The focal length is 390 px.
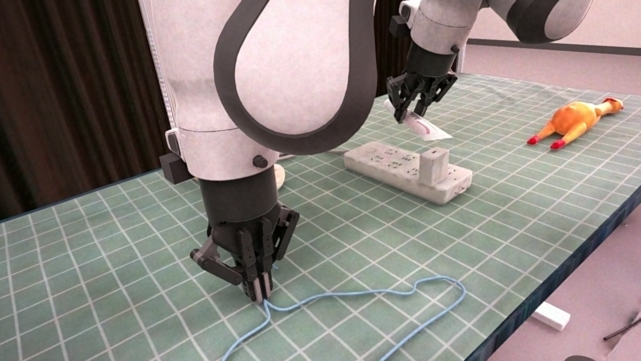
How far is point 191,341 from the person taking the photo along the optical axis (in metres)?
0.421

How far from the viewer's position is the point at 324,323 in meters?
0.428

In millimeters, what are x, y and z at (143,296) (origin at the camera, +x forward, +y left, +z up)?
(489, 220, -144)

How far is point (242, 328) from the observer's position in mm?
431

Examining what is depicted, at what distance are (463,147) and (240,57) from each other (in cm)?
68.4

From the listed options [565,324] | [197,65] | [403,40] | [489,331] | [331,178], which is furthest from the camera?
[403,40]

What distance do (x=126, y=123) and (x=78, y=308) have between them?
1.819 feet

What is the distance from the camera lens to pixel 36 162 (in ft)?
2.688

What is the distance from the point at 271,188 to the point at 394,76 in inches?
55.35

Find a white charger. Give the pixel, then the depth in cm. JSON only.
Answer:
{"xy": [432, 173], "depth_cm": 60.3}

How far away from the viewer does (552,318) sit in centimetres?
118.2

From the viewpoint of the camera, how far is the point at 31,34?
757 millimetres

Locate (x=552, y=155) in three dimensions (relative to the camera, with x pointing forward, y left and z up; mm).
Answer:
(745, -440, 47)

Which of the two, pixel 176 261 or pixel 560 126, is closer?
pixel 176 261

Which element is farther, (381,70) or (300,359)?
(381,70)

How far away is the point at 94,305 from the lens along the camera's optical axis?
0.482 metres

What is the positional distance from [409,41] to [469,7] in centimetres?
108.3

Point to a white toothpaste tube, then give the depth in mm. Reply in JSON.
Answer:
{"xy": [430, 133], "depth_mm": 695}

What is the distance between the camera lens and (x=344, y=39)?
0.694ft

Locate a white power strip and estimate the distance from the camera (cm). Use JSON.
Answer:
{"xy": [365, 160], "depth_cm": 72.1}

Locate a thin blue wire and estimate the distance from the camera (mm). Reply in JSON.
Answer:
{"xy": [355, 293], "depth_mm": 452}
